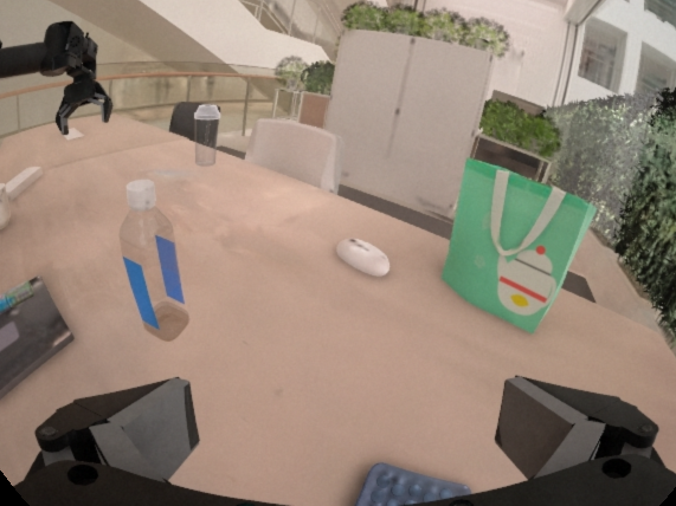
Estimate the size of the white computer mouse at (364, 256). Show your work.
Physical span ≈ 11.4 cm
Edge pixels: (338, 243), (389, 269)
Apparent span = sqrt((389 - 338)^2 + (269 - 243)^2) = 57 px
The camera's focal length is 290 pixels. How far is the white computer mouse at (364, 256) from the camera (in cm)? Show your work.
Distance from the camera = focal length * physical span / apparent span = 290 * 11.4 / 57 = 58.0 cm
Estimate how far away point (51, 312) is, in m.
0.262
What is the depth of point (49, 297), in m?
0.281
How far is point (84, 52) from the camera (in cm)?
38.6
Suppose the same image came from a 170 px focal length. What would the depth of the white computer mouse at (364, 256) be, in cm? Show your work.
Distance from the camera = focal length * physical span / apparent span = 170 * 11.4 / 57 = 34.0 cm
